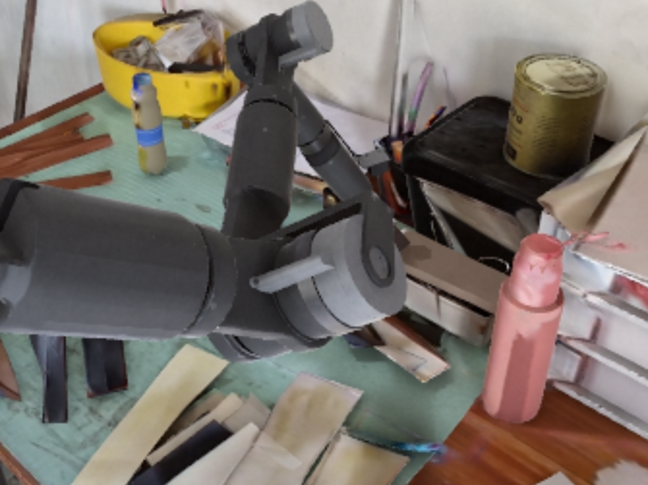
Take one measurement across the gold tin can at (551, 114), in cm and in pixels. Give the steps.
True size ≈ 10.2 cm
Edges: (510, 109), (595, 121)
Size in the image = √((595 - 510)² + (121 - 109)²) = 86 px
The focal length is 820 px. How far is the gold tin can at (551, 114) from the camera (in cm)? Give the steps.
Distance from the camera = focal length × true size / size in the image = 820 × 10.2 / 86 = 97.3 cm
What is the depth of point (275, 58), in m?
0.817
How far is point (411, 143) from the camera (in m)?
1.133
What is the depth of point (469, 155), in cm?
110.3
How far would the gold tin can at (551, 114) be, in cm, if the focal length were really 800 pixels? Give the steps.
Distance from the camera = focal length × true size / size in the image = 800 × 10.2 / 86 = 94.9 cm
